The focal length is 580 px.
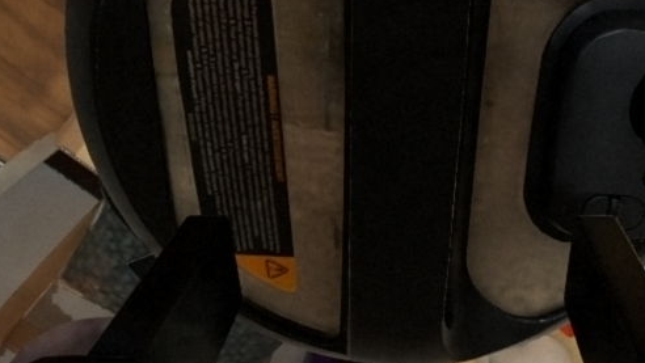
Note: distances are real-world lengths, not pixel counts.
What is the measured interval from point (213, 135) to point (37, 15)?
1.331 meters

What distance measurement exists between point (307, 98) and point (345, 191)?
0.037 meters

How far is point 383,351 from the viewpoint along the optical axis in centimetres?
20.5

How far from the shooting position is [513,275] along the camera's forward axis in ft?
0.745

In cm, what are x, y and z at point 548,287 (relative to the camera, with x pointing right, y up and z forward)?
(9.4, -4.4, 23.0)

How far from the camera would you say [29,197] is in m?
1.369

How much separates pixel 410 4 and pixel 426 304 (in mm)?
93

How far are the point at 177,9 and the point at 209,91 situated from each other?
2.9cm

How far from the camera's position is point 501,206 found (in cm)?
21.1

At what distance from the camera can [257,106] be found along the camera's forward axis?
209 mm

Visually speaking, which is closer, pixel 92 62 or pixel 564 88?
pixel 564 88

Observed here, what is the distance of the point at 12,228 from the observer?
1299 mm

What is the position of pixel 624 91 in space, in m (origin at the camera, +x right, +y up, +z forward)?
(0.100, 0.030, 0.176)

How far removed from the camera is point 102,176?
24.7 centimetres

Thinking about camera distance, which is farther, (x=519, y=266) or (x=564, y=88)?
(x=519, y=266)

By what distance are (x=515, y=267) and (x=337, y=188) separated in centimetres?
7.9

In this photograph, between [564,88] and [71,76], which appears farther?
[71,76]

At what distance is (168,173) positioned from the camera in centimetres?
23.1

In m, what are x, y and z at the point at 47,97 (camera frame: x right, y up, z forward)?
(-0.619, 0.200, 1.478)

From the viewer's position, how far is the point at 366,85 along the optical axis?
0.151 meters

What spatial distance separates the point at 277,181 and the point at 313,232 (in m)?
0.025
